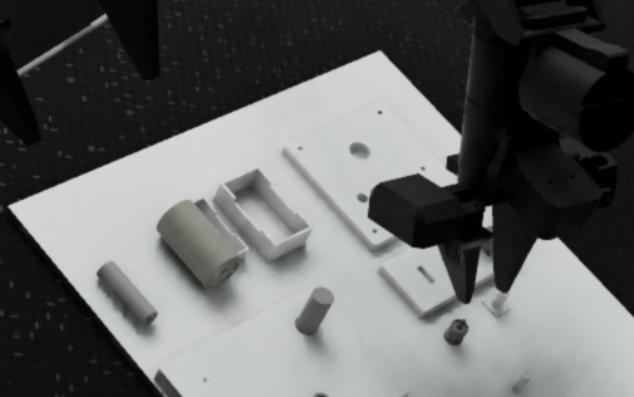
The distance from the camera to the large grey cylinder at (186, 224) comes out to 1.29 meters.
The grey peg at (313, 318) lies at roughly 1.27 meters from the camera.
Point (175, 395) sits 1.22 meters from the camera.
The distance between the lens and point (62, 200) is 1.31 meters.
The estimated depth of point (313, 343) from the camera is 1.28 meters.
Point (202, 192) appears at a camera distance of 1.36 meters.
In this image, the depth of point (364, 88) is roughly 1.49 meters.
